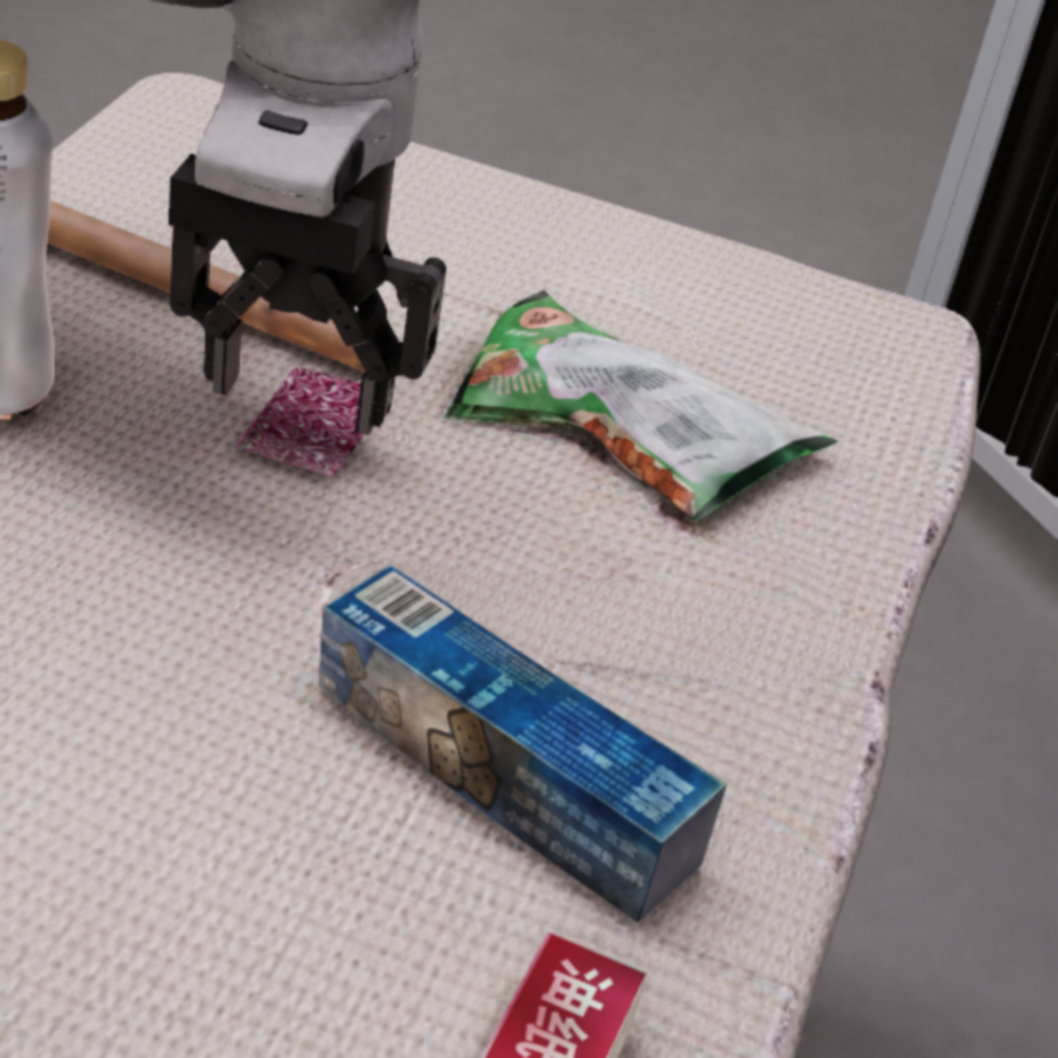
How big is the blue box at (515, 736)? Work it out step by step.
Physical size ≈ 20.1 cm
Edges: (329, 605), (700, 866)
Apparent size = √((700 - 329)² + (866 - 605)²) = 454 px
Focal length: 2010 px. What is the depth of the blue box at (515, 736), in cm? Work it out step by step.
Depth = focal length · physical size / apparent size = 2010 · 20.1 / 454 = 89.0 cm
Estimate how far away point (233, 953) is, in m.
0.812
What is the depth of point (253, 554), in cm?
100.3
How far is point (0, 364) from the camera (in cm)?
102.4
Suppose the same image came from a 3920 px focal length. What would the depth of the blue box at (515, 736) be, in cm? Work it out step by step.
Depth = focal length · physical size / apparent size = 3920 · 20.1 / 454 = 173.6 cm
